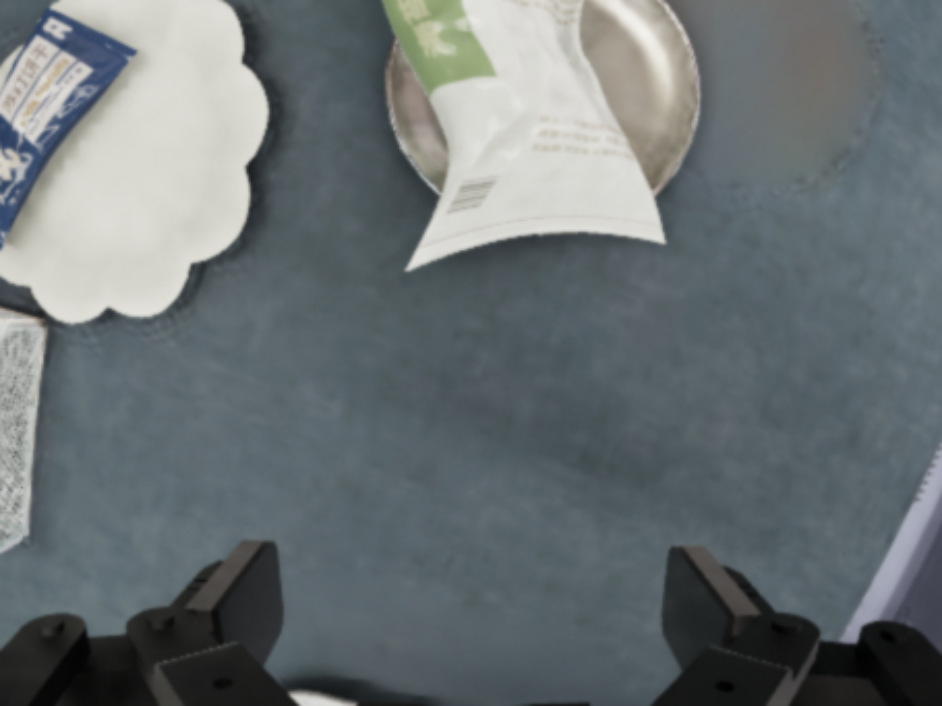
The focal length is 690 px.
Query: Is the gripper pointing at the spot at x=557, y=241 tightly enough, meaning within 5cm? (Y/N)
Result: N
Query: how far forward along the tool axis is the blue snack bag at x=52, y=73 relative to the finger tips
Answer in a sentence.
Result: Along where the gripper points, the separation between its tips and the blue snack bag at x=52, y=73 is 12.8cm.
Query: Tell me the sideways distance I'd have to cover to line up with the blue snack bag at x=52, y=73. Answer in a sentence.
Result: Relative to the jaws, the side-to-side position of the blue snack bag at x=52, y=73 is 19.0cm to the left.
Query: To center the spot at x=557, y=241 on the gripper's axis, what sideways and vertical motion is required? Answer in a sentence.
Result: The sideways and vertical offset from the gripper's axis to the spot at x=557, y=241 is 3.7cm to the right and 8.4cm up.
